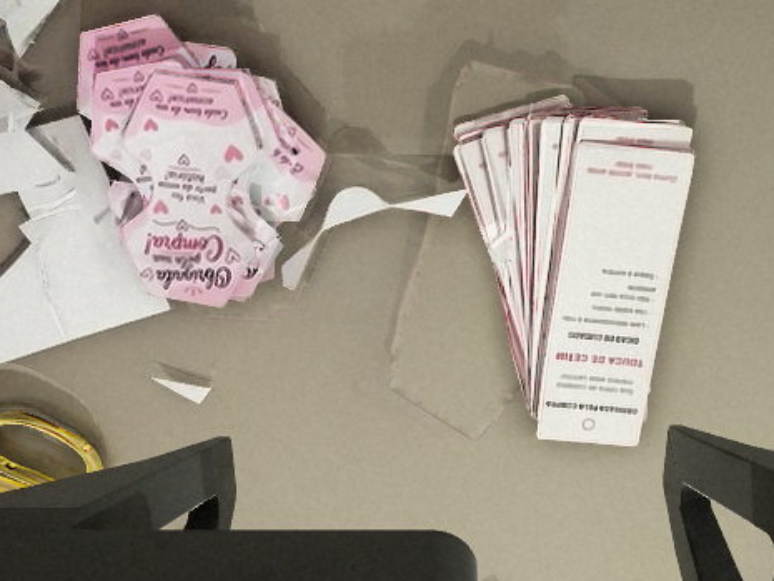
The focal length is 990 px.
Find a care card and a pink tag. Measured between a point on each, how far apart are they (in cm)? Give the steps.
Care card: pixel (636, 198), depth ≈ 36.3 cm
Pink tag: pixel (112, 94), depth ≈ 34.4 cm
Offset in the image plane ≈ 18.9 cm
Depth offset = 36.3 - 34.4 = 1.9 cm
Total distance = sqrt(offset in the image plane^2 + depth offset^2) = sqrt(18.9^2 + 1.9^2) = 19.0 cm
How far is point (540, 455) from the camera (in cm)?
42.0
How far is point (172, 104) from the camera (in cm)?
34.4
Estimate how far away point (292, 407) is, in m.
0.411
